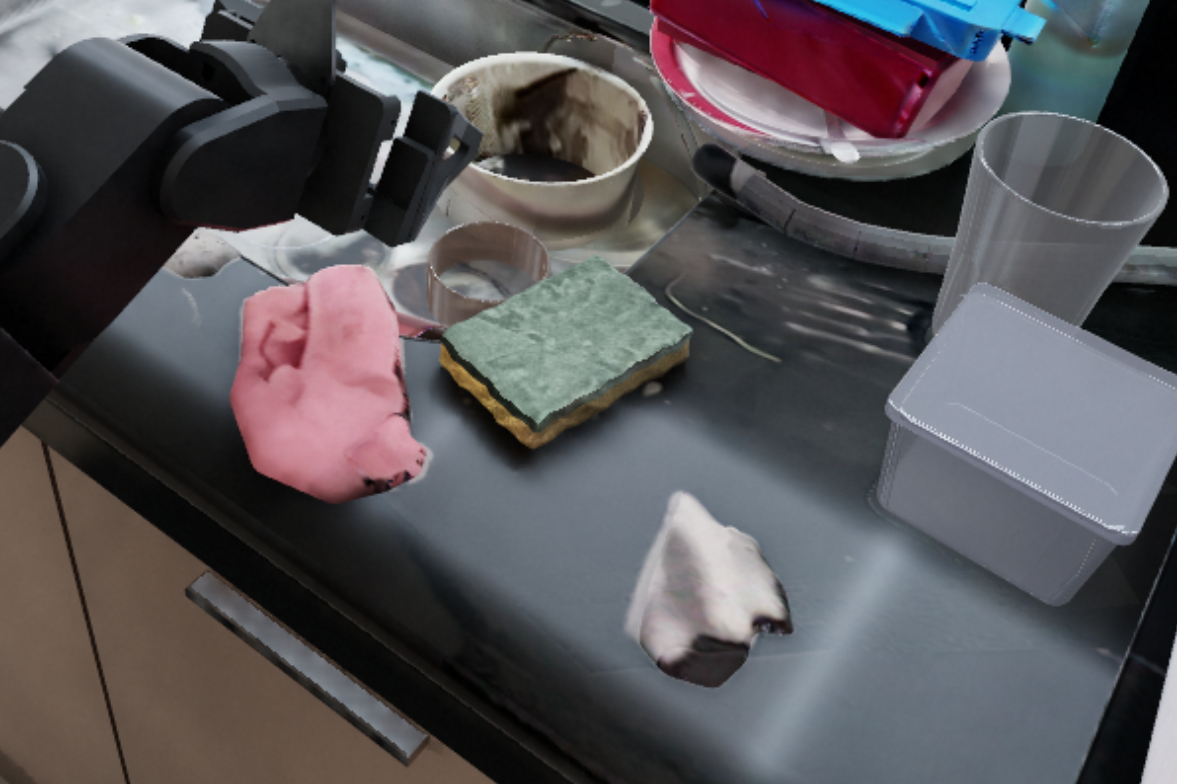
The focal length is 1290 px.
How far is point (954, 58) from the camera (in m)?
0.720
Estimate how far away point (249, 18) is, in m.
0.580
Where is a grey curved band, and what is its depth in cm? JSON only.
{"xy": [911, 255], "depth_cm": 72.0}
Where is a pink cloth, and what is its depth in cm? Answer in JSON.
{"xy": [309, 354], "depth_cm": 63.1}
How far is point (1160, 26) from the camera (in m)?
0.810
